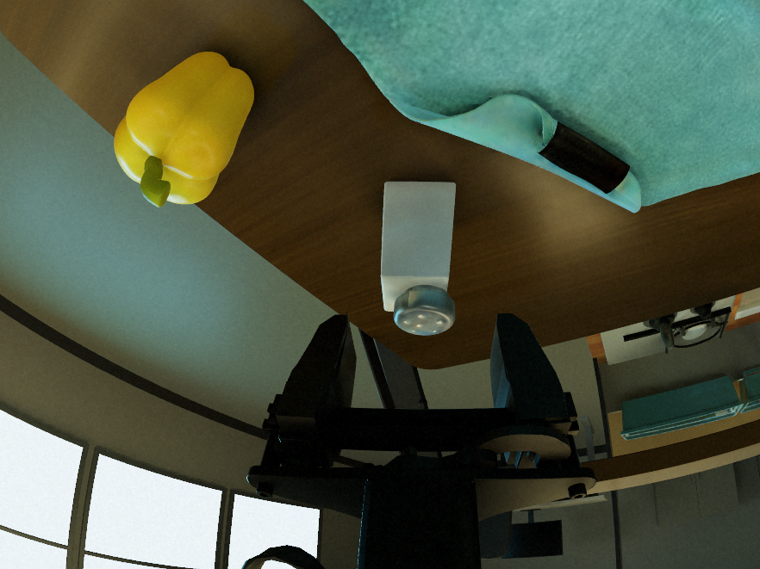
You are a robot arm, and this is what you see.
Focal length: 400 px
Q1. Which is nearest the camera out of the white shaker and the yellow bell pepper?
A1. yellow bell pepper

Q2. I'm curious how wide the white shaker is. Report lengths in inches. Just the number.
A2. 1.2

